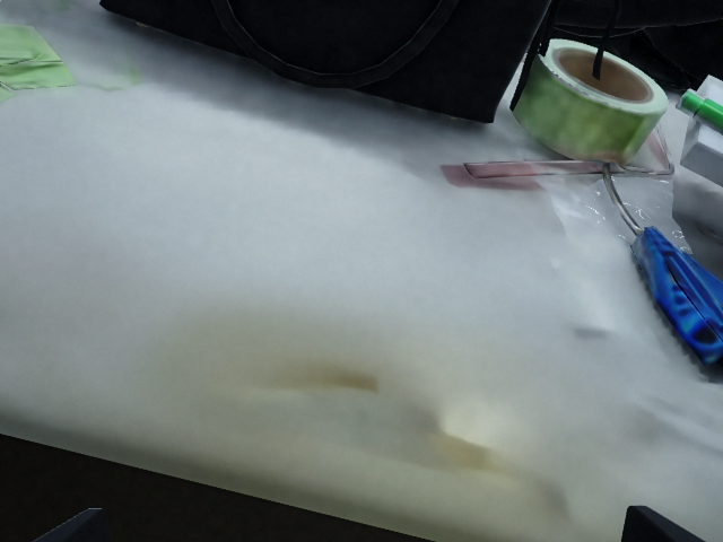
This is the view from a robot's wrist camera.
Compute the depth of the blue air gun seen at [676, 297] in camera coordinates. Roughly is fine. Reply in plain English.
It's about 14 inches away.
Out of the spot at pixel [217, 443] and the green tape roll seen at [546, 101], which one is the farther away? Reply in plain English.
I'd go with the green tape roll seen at [546, 101].
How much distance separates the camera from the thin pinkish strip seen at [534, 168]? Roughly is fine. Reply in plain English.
It's 18 inches away.
